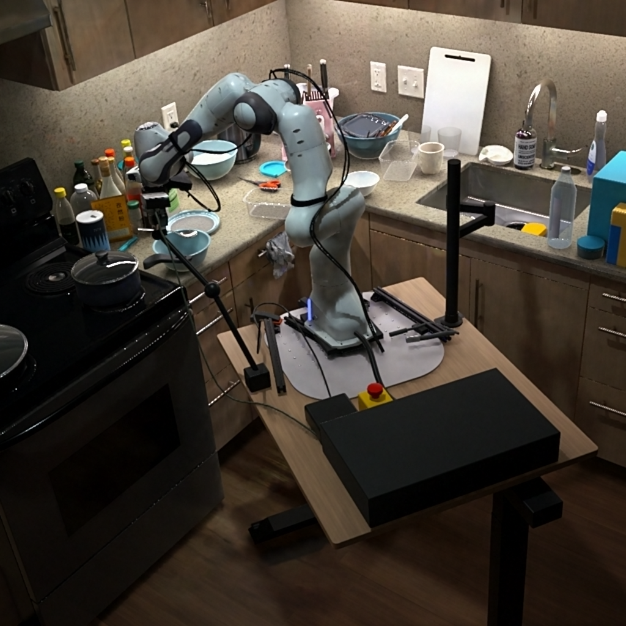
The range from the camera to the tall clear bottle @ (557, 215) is 2.75 meters.
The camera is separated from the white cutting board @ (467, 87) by 3.36 meters.
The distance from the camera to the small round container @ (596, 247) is 2.72 meters.
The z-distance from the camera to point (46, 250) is 2.91 meters.
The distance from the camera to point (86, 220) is 2.90 meters.
